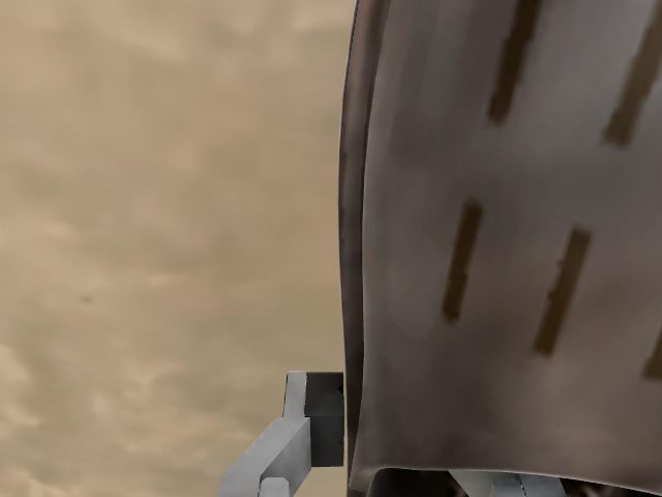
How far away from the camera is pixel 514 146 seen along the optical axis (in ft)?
0.251

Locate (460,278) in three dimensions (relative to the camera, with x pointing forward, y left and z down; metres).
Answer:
(0.087, -0.022, 0.005)

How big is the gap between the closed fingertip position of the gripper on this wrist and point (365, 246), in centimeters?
5.2

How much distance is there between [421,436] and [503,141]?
0.188ft

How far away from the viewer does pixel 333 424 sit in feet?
0.401

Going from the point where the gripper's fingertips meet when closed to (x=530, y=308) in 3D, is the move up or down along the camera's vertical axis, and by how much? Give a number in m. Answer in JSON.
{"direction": "up", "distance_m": 0.028}

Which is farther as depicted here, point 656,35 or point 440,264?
point 440,264

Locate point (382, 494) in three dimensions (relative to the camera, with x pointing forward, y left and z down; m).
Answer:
(0.163, -0.016, 0.077)

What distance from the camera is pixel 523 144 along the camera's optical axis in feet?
0.249

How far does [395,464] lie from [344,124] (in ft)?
0.232

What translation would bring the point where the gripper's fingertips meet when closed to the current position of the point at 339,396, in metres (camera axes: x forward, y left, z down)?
(-0.015, 0.010, -0.002)

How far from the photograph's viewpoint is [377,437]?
114 millimetres

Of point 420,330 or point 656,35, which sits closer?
point 656,35

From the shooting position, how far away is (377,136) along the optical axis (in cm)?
9.6

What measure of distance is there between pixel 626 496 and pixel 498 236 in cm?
11.4

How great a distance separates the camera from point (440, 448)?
3.84 inches

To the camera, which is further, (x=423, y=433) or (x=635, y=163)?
(x=423, y=433)

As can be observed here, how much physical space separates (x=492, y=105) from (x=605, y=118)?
15 mm

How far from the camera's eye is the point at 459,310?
0.290ft

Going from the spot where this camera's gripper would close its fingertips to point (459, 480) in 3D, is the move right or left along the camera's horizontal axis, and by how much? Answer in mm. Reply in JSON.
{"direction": "right", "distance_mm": 19}

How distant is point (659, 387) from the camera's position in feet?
0.268

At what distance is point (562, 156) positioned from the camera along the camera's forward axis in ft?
0.244

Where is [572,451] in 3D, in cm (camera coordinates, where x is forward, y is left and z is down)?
(8.7, -4.0, 3.4)

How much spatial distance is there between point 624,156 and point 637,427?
0.145 ft
